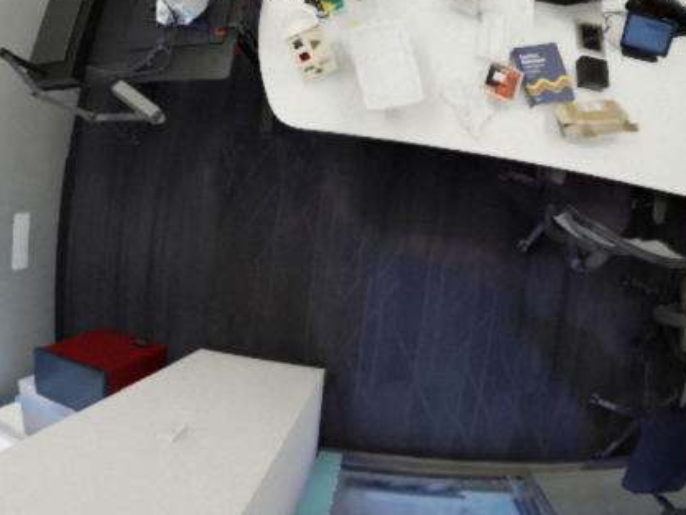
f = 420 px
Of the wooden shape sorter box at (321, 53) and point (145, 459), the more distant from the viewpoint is the wooden shape sorter box at (321, 53).
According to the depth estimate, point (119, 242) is 2.39 m from the camera.
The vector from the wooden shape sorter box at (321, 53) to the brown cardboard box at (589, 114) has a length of 0.99 m.
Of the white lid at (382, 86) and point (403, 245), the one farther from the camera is point (403, 245).
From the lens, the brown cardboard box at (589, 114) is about 1.30 m away.
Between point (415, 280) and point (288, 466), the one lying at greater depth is point (415, 280).
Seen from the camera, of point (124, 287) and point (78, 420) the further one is point (124, 287).
